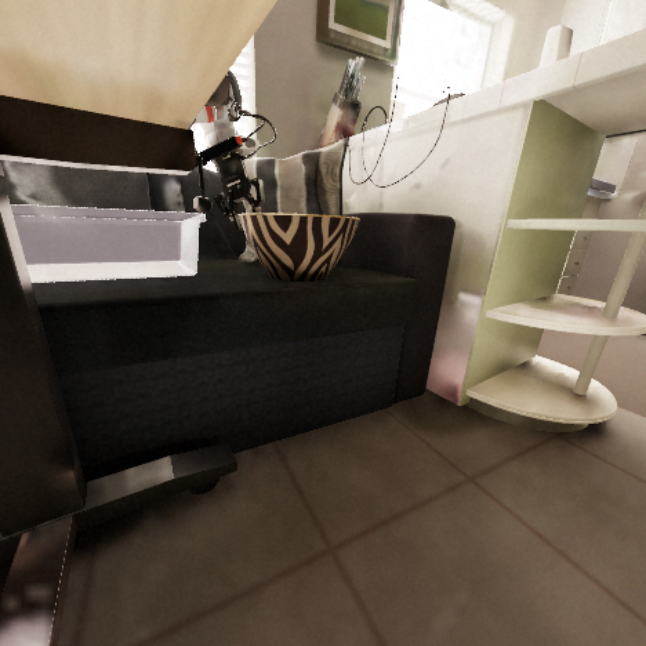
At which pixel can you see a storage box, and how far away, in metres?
(120, 243), 0.619 metres

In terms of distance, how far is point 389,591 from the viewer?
48.8cm

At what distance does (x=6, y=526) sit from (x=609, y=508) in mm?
1176

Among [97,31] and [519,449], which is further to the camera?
[519,449]

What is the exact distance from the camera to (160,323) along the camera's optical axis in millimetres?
522

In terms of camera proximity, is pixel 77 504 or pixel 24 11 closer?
pixel 24 11

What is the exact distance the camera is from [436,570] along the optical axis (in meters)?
0.528

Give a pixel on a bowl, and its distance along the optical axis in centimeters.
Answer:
[307, 258], 67.8 centimeters

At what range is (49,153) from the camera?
347 millimetres

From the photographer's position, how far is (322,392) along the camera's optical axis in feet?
2.724

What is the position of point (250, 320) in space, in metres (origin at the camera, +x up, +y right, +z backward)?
(-0.001, -0.162, -0.610)

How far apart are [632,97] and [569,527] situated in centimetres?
100.3

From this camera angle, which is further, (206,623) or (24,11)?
(206,623)

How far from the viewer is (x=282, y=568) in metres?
0.502

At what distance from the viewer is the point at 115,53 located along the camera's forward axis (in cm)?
23.9

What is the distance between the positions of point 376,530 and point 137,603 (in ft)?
1.415

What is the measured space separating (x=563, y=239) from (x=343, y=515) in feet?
3.919

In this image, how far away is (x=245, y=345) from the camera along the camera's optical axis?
0.621m

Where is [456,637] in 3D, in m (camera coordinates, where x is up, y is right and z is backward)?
(-0.476, 0.195, -0.442)
